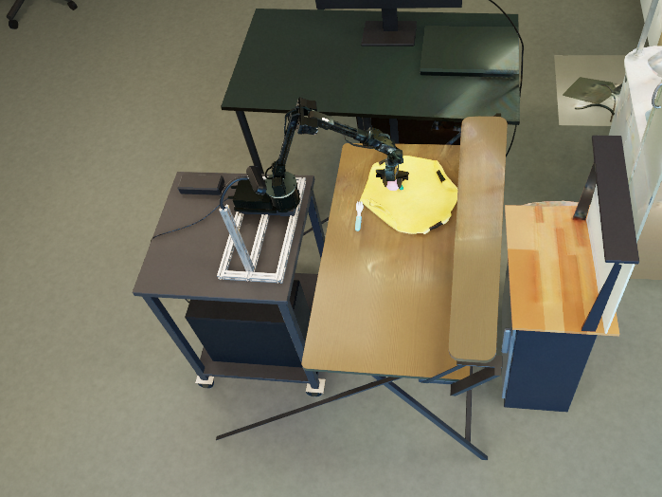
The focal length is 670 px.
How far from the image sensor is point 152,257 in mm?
2075

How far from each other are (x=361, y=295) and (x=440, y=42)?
3.902 feet

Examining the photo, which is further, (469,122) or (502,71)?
(502,71)

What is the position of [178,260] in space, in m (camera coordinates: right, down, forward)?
(-0.459, 0.035, 2.054)

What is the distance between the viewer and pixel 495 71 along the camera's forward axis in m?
2.43

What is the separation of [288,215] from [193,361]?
27.47 inches

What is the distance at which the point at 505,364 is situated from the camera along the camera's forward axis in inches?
88.28

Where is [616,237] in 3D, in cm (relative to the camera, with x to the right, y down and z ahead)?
(69.6, -2.6, 160.9)

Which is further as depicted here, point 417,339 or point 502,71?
point 502,71

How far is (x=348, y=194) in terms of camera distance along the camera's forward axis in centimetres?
211.8

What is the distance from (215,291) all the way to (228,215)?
0.31m

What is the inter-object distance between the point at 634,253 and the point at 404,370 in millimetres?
639

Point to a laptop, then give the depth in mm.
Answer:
(456, 58), 2496 mm

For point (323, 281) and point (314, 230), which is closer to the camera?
point (323, 281)

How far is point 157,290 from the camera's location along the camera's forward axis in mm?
2002

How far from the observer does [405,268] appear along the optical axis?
1933 mm

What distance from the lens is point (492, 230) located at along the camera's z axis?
1809 millimetres

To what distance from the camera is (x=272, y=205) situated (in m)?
2.05
